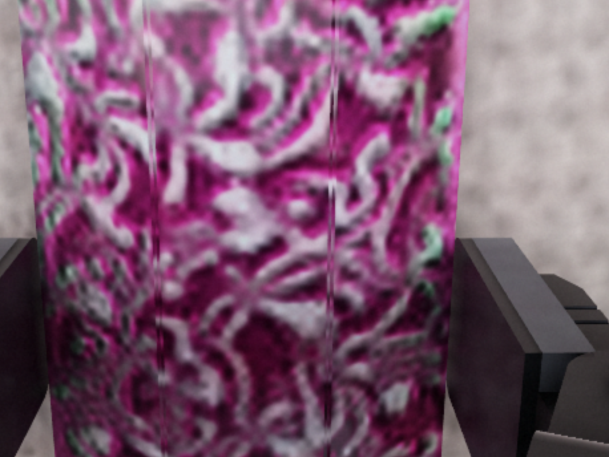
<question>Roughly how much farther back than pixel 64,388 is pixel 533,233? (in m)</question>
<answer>0.026</answer>
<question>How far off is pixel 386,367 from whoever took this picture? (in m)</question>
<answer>0.125</answer>
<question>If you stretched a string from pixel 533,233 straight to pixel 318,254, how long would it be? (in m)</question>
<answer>0.050</answer>
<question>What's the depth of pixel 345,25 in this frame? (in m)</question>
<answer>0.108</answer>
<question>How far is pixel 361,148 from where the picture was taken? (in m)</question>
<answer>0.114</answer>
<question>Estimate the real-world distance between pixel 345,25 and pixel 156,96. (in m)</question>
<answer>0.022</answer>
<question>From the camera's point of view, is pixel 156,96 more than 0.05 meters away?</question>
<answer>yes</answer>
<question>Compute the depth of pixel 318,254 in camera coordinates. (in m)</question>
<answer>0.116</answer>
